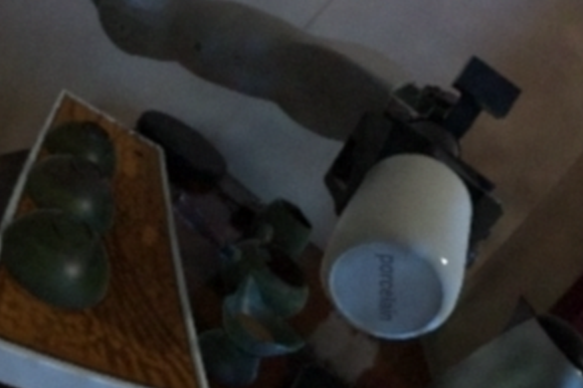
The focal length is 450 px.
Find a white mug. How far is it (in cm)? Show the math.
Pixel: (381, 289)
Edge pixels: (338, 224), (463, 266)
Apparent size = sqrt((463 - 338)**2 + (266 - 224)**2) = 132 px
True size ~ 6.6 cm
Depth = focal length * true size / apparent size = 450 * 6.6 / 132 = 22.5 cm
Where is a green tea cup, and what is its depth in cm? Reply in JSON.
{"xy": [32, 249], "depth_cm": 22.4}
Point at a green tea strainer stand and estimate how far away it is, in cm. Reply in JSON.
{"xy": [247, 313], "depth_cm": 36.3}
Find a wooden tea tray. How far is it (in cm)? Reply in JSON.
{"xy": [128, 359], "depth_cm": 24.4}
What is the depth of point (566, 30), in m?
0.700
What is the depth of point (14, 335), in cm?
19.2
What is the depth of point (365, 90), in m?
0.417
